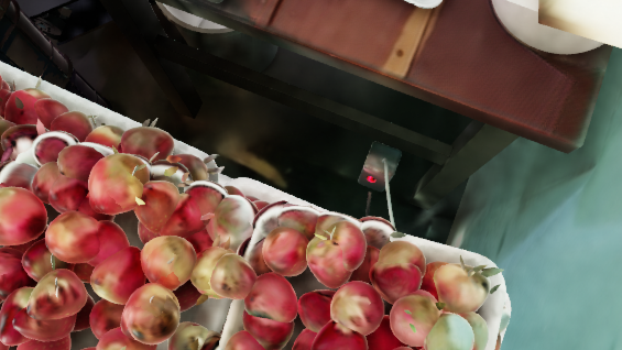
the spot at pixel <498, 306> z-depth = 29.4 cm
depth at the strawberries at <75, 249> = 28.6 cm
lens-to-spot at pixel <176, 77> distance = 115.1 cm
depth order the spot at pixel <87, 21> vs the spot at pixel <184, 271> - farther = The spot at pixel <87, 21>
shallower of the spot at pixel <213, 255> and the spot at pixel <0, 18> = The spot at pixel <213, 255>
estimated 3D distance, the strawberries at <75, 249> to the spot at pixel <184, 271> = 5.8 cm
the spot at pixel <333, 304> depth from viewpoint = 28.3 cm
